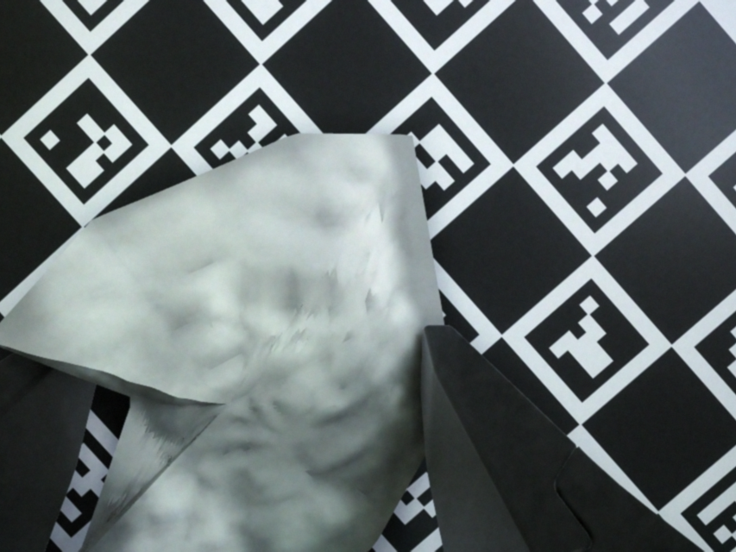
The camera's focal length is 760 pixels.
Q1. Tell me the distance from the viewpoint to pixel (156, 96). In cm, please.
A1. I'd estimate 12.4 centimeters.

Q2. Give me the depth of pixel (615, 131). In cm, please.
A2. Somewhere near 12.5 centimeters.

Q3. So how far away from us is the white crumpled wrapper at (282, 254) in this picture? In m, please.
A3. Maybe 0.109 meters.

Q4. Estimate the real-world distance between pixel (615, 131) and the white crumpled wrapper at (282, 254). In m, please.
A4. Somewhere around 0.059 meters.

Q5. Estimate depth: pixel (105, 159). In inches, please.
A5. Roughly 4.9 inches.

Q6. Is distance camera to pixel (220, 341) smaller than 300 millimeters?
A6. Yes.

